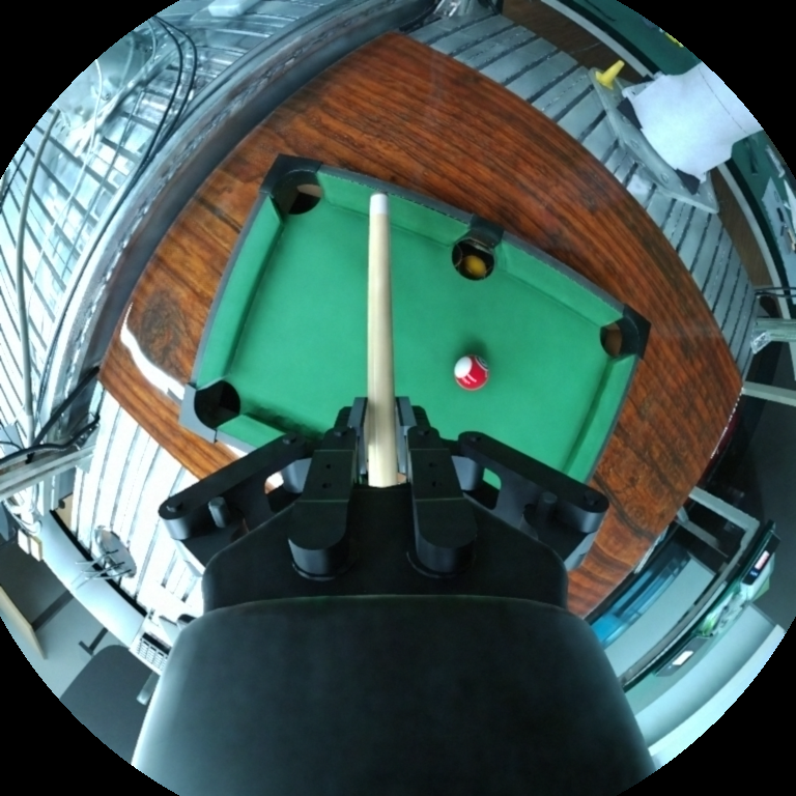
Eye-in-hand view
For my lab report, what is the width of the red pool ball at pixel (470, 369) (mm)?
I'd estimate 24 millimetres.
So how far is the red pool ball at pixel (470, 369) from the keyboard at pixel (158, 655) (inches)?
Looks like 31.1 inches.
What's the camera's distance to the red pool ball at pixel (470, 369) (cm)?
Roughly 20.8 centimetres from the viewpoint.
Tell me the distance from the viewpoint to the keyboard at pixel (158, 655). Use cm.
The depth is 34.8 centimetres.
